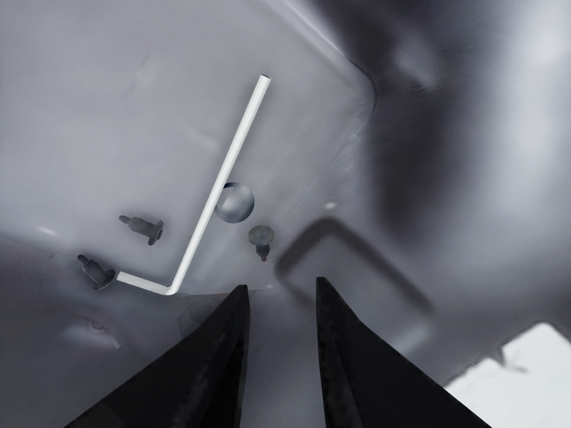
**Question:** Estimate how far from the lens the push-pin clip at (260, 232) is.
**Answer:** Approximately 14.4 cm.

**Question:** Estimate how far from the lens the spot at (235, 393) is.
**Answer:** Approximately 9.5 cm.

**Question:** Estimate how far from the lens the spot at (413, 369) is.
**Answer:** Approximately 5.9 cm.

**Question:** Estimate how far from the lens the spot at (320, 310) is.
**Answer:** Approximately 9.3 cm.

**Question:** Estimate how far from the lens the spot at (194, 399) is.
**Answer:** Approximately 6.1 cm.

**Question:** Estimate how far from the lens the spot at (211, 322) is.
**Answer:** Approximately 8.5 cm.

